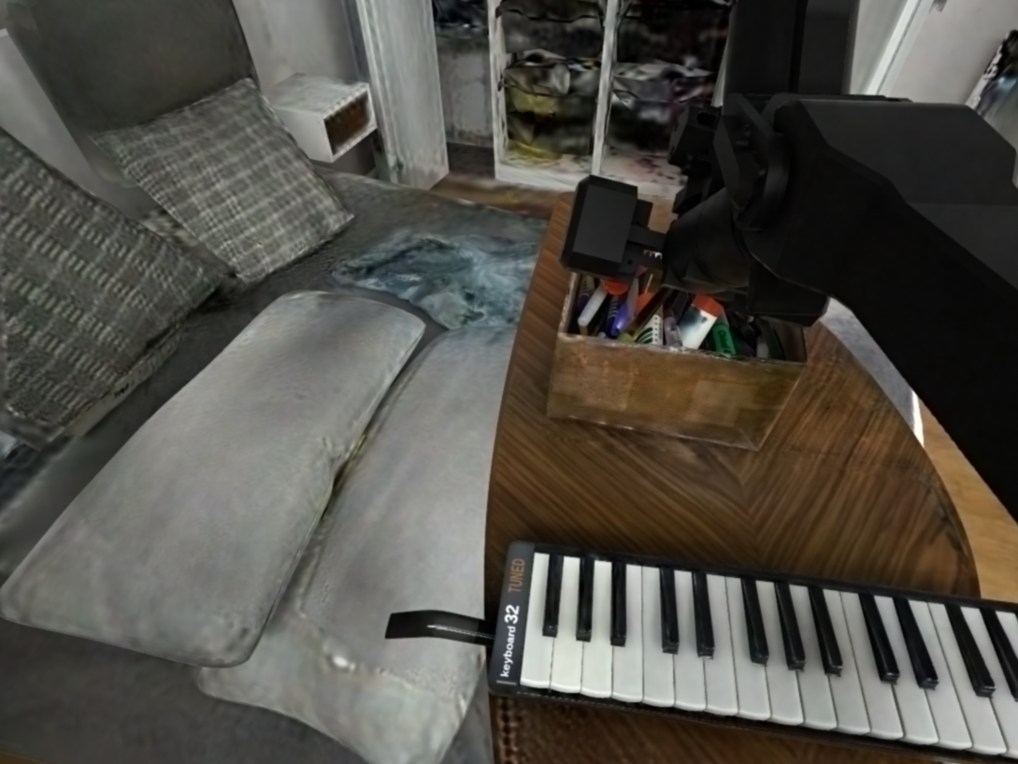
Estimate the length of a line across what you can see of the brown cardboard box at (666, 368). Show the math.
Physical size ~ 19.3 cm
Opposite edges: (556, 344), (790, 395)
Size in pixels = sqrt((790 - 556)**2 + (395 - 344)**2) = 239 px
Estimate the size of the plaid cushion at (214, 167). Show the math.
Physical size ~ 46.8 cm
Opposite edges: (174, 111), (285, 264)
Size in pixels = sqrt((285 - 174)**2 + (264 - 111)**2) = 189 px
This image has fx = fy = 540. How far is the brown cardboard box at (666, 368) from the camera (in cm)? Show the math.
Distance = focal length * physical size / size in pixels = 540 * 19.3 / 239 = 43.6 cm
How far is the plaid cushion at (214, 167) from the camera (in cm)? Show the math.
Distance = focal length * physical size / size in pixels = 540 * 46.8 / 189 = 133.7 cm
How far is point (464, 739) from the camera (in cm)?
75.7
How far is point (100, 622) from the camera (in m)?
0.624
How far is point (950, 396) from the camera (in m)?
0.129
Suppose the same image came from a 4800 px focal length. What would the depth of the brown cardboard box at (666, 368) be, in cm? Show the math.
Distance = focal length * physical size / size in pixels = 4800 * 19.3 / 239 = 387.6 cm
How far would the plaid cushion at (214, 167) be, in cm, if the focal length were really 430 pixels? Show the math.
Distance = focal length * physical size / size in pixels = 430 * 46.8 / 189 = 106.5 cm
